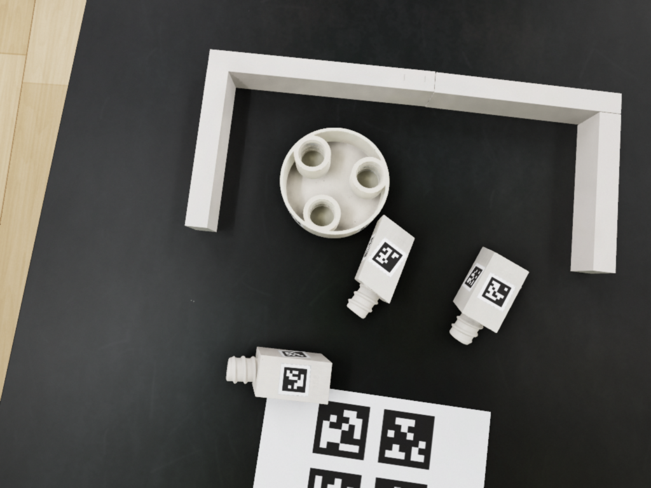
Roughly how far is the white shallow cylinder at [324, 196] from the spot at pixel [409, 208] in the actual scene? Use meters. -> 0.089
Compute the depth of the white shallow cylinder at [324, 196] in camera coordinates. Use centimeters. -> 31.6
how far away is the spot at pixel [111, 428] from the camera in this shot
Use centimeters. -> 32.3
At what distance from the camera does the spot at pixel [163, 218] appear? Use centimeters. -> 34.2
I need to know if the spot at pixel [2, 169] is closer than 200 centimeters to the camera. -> yes
